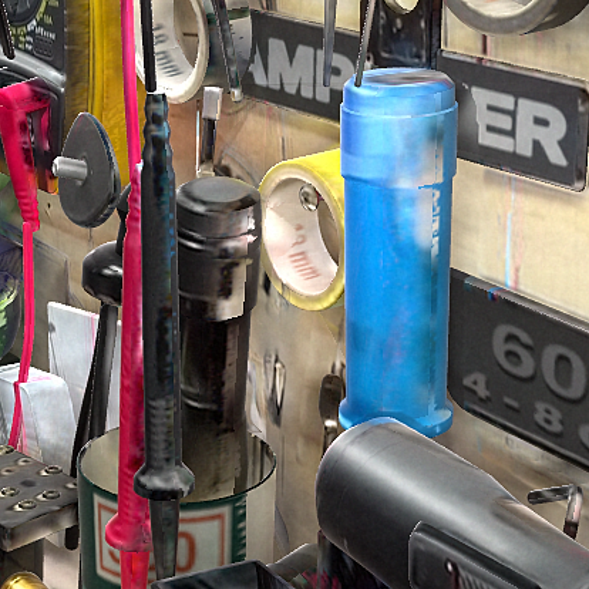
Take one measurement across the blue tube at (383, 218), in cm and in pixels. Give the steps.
Actual size ≈ 2.8 cm
Edges: (344, 218), (450, 219)
Apparent size = √((450 - 344)² + (219 - 218)²) = 106 px
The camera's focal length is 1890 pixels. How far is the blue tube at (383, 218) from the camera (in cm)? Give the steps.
Depth = focal length × actual size / apparent size = 1890 × 2.8 / 106 = 49.9 cm
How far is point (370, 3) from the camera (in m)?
0.476
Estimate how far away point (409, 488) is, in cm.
47.7
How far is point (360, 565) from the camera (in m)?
0.510
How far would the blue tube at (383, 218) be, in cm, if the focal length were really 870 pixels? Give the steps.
Depth = focal length × actual size / apparent size = 870 × 2.8 / 106 = 23.0 cm
